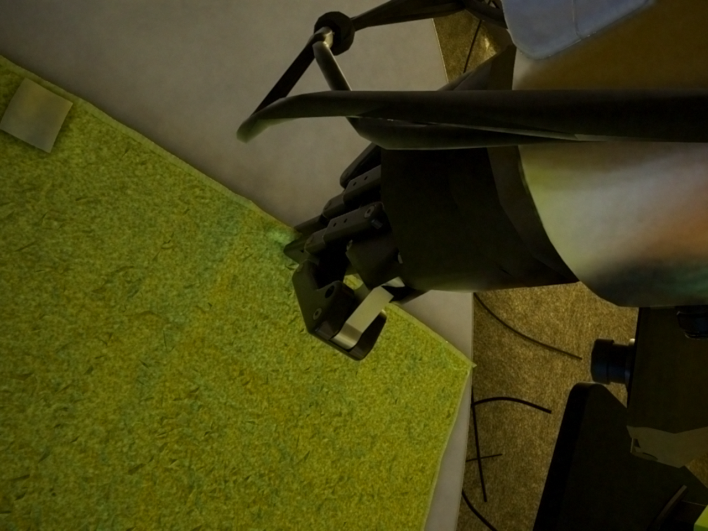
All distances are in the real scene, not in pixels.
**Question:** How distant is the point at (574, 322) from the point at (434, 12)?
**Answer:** Approx. 171.6 cm.

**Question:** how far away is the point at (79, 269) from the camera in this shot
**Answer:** Approx. 22.4 cm.

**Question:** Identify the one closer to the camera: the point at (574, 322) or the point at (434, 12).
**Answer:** The point at (434, 12).

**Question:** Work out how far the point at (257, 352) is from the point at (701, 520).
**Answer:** Approx. 46.7 cm.

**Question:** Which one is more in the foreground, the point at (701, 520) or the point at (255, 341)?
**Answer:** The point at (255, 341).

